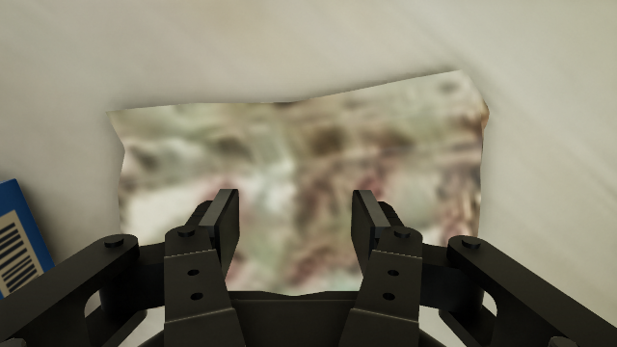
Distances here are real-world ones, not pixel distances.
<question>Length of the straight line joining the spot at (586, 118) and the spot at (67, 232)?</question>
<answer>9.2 inches</answer>
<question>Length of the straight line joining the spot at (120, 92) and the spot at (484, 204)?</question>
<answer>6.5 inches</answer>
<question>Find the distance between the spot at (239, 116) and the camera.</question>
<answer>6.0 inches</answer>
